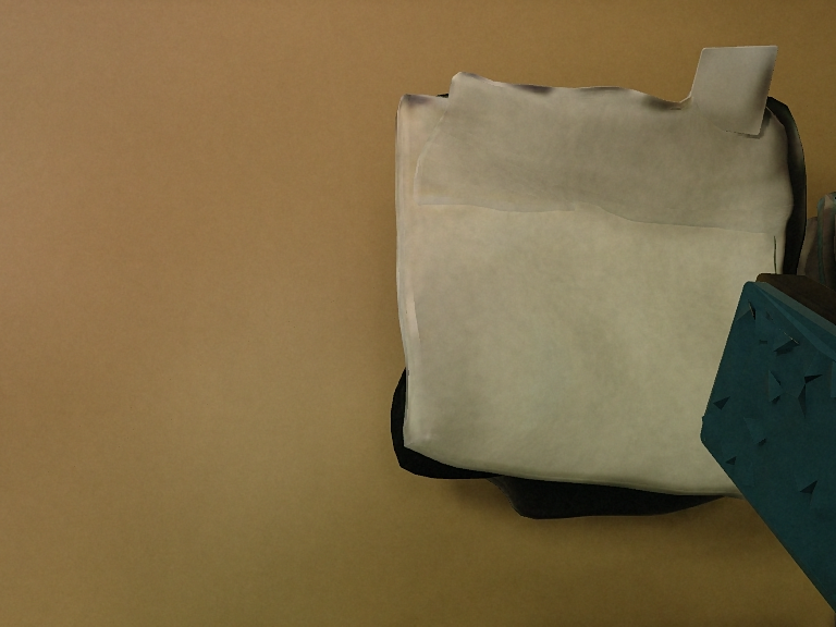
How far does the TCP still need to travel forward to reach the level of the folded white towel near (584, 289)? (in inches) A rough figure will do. 6 in
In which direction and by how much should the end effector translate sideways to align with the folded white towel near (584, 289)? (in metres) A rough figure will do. right 0.08 m
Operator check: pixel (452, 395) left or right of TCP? right
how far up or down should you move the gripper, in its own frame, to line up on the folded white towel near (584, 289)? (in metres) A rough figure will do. down 0.05 m
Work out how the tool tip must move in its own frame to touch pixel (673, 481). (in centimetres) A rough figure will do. right 10 cm; down 11 cm; forward 11 cm
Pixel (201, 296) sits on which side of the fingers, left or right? left
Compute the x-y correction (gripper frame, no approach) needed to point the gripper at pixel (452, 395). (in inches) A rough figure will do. right 1 in; down 3 in
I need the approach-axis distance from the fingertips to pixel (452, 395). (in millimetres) 122 mm
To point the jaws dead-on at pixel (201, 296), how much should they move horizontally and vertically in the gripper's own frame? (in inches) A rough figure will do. left 3 in; down 3 in
